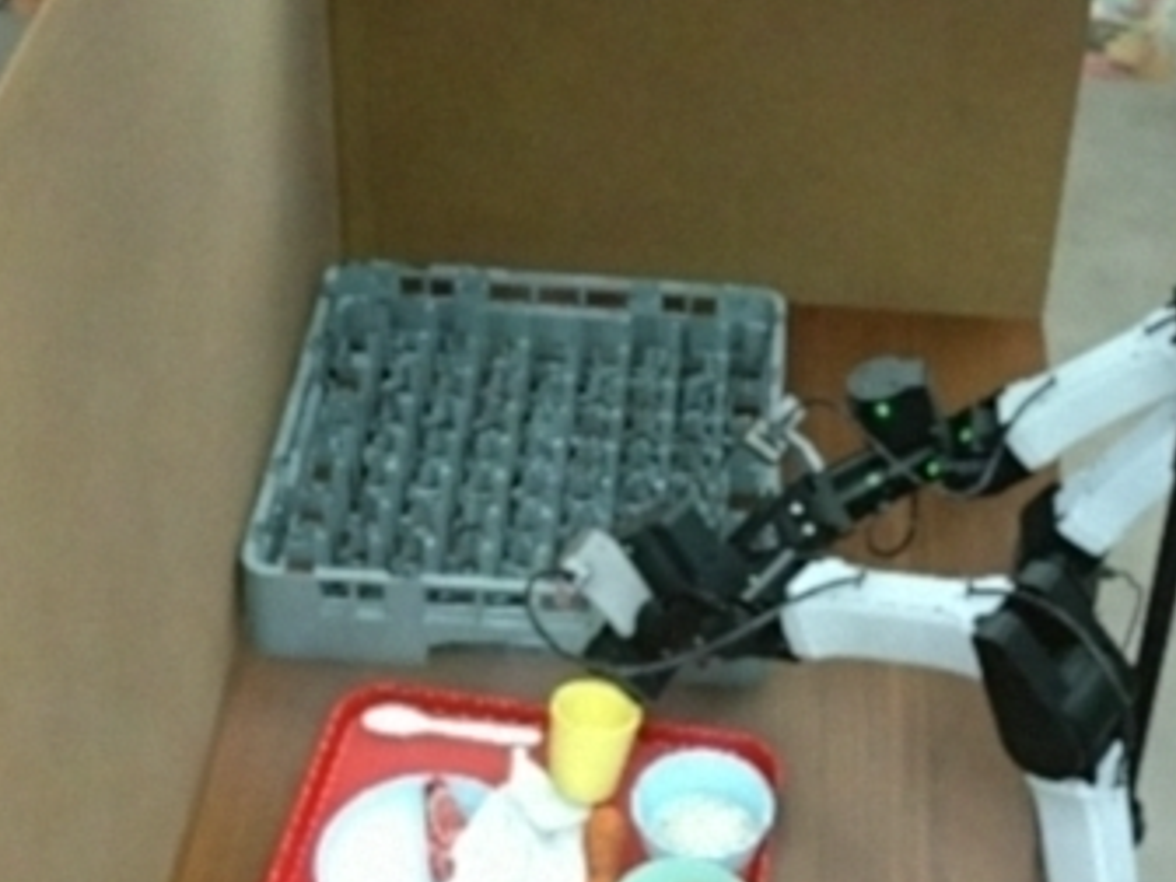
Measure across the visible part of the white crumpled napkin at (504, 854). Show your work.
True span ≈ 11.4 cm
Opposite edges: (451, 850), (584, 862)
Span in the image = √((584 - 451)² + (862 - 850)²) = 134 px
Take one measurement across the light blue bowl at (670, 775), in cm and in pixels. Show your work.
True span ≈ 12.0 cm
Opposite edges: (633, 796), (769, 822)
Span in the image = √((769 - 633)² + (822 - 796)²) = 138 px
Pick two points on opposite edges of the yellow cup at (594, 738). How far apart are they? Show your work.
True span ≈ 10.4 cm
Opposite edges: (590, 801), (598, 683)
Span in the image = √((598 - 590)² + (801 - 683)²) = 118 px
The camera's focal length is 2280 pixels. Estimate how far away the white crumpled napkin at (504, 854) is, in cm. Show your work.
Depth = focal length · true span / span in the image = 2280 · 11.4 / 134 = 194.0 cm
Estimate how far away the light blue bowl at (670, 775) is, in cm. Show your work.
Depth = focal length · true span / span in the image = 2280 · 12.0 / 138 = 198.3 cm
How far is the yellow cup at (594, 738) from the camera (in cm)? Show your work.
Depth = focal length · true span / span in the image = 2280 · 10.4 / 118 = 200.9 cm
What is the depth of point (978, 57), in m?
2.412
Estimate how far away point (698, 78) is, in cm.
244.0
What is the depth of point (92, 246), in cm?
157.1
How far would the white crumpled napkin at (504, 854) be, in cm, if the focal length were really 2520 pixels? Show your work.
Depth = focal length · true span / span in the image = 2520 · 11.4 / 134 = 214.4 cm
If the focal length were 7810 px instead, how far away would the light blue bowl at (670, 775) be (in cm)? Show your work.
Depth = focal length · true span / span in the image = 7810 · 12.0 / 138 = 679.1 cm
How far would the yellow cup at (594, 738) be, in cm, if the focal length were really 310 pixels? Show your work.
Depth = focal length · true span / span in the image = 310 · 10.4 / 118 = 27.3 cm
